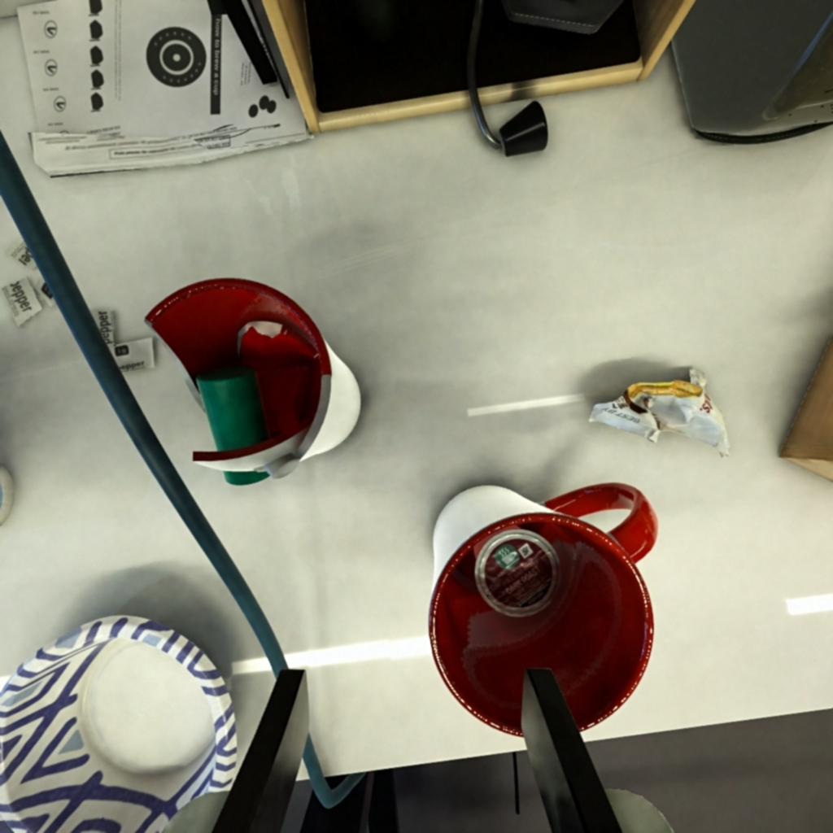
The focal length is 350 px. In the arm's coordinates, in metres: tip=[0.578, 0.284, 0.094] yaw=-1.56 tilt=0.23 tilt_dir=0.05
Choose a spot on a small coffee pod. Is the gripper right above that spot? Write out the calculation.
Small coffee pod: pixel (508, 576)
Where the gripper would land: (418, 537)
Error right in the picture ≈ 0.051 m
Error up in the picture ≈ -0.006 m
Picture right, in the arm's axes = (cos(yaw), sin(yaw)) = (cos(-1.56), sin(-1.56)) = (0.011, -1.000)
Picture up, in the arm's axes = (-sin(yaw), cos(yaw)) = (1.000, 0.011)
Move = error right × picture right + error up × picture up = 0.051 × (0.011, -1.000) + (-0.006) × (1.000, 0.011) = (-0.005, -0.051) m
New position = tip + move = (0.578, 0.284) + (-0.005, -0.051) = (0.573, 0.233) m
Length of the move = √((-0.005)² + (-0.051)²) = 0.051 m
Lined up (within 0.02 m)? 0.051 ≥ 0.02, so no
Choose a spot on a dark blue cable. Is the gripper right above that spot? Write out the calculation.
Dark blue cable: pixel (133, 413)
Where the gripper would land: (418, 537)
Error right in the picture ≈ -0.117 m
Error up in the picture ≈ 0.084 m
Picture right, in the arm's axes = (cos(yaw), sin(yaw)) = (cos(-1.56), sin(-1.56)) = (0.011, -1.000)
Picture up, in the arm's axes = (-sin(yaw), cos(yaw)) = (1.000, 0.011)
Move = error right × picture right + error up × picture up = -0.117 × (0.011, -1.000) + 0.084 × (1.000, 0.011) = (0.083, 0.118) m
New position = tip + move = (0.578, 0.284) + (0.083, 0.118) = (0.661, 0.402) m
Length of the move = √(0.083² + 0.118²) = 0.144 m
Lined up (within 0.02 m)? 0.144 ≥ 0.02, so no
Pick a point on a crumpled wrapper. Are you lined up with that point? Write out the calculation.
Crumpled wrapper: pixel (665, 410)
Where the gripper would land: (418, 537)
Error right in the picture ≈ 0.160 m
Error up in the picture ≈ 0.091 m
Picture right, in the arm's axes = (cos(yaw), sin(yaw)) = (cos(-1.56), sin(-1.56)) = (0.011, -1.000)
Picture up, in the arm's axes = (-sin(yaw), cos(yaw)) = (1.000, 0.011)
Move = error right × picture right + error up × picture up = 0.160 × (0.011, -1.000) + 0.091 × (1.000, 0.011) = (0.093, -0.159) m
New position = tip + move = (0.578, 0.284) + (0.093, -0.159) = (0.671, 0.125) m
Length of the move = √(0.093² + (-0.159)²) = 0.184 m
Lined up (within 0.02 m)? 0.184 ≥ 0.02, so no
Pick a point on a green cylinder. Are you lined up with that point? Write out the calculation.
Green cylinder: pixel (220, 402)
Where the gripper would land: (418, 537)
Error right in the picture ≈ -0.099 m
Error up in the picture ≈ 0.092 m
Picture right, in the arm's axes = (cos(yaw), sin(yaw)) = (cos(-1.56), sin(-1.56)) = (0.011, -1.000)
Picture up, in the arm's axes = (-sin(yaw), cos(yaw)) = (1.000, 0.011)
Move = error right × picture right + error up × picture up = -0.099 × (0.011, -1.000) + 0.092 × (1.000, 0.011) = (0.091, 0.100) m
New position = tip + move = (0.578, 0.284) + (0.091, 0.100) = (0.669, 0.384) m
Length of the move = √(0.091² + 0.100²) = 0.135 m
Lined up (within 0.02 m)? 0.135 ≥ 0.02, so no
